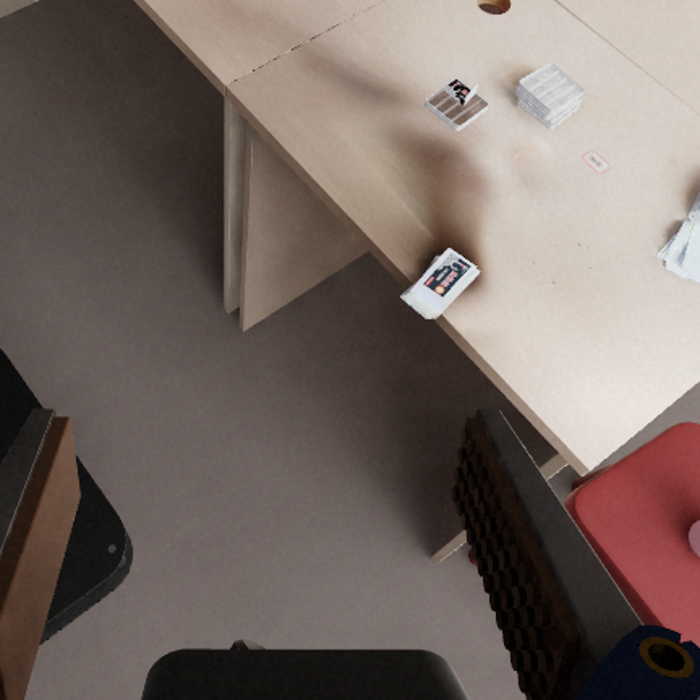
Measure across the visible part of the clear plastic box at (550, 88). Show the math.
Real span ≈ 6.8 cm
Edge pixels: (533, 73), (568, 104)
Apparent span = √((568 - 533)² + (104 - 73)²) = 47 px
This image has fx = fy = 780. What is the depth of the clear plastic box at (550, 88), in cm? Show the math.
Distance = focal length · real span / apparent span = 780 · 6.8 / 47 = 112.9 cm
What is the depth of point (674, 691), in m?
0.090
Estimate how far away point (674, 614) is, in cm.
110.0
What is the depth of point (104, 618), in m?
1.505
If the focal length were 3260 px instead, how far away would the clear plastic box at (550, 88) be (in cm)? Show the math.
Distance = focal length · real span / apparent span = 3260 · 6.8 / 47 = 471.7 cm
